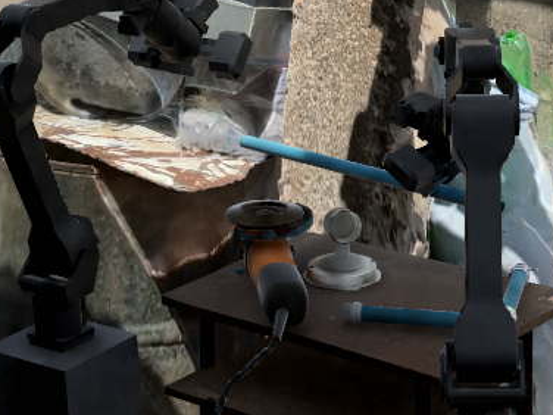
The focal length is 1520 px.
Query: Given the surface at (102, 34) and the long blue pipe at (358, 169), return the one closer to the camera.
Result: the long blue pipe at (358, 169)
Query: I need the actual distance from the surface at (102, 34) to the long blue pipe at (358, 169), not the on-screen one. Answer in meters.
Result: approximately 0.59 meters
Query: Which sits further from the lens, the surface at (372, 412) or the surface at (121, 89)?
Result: the surface at (121, 89)
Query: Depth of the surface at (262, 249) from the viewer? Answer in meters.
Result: approximately 2.12 meters
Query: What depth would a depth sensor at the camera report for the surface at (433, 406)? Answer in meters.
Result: approximately 2.02 meters
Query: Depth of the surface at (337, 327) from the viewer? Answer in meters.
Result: approximately 2.01 meters
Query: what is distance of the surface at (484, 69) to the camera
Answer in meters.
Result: approximately 1.72 meters
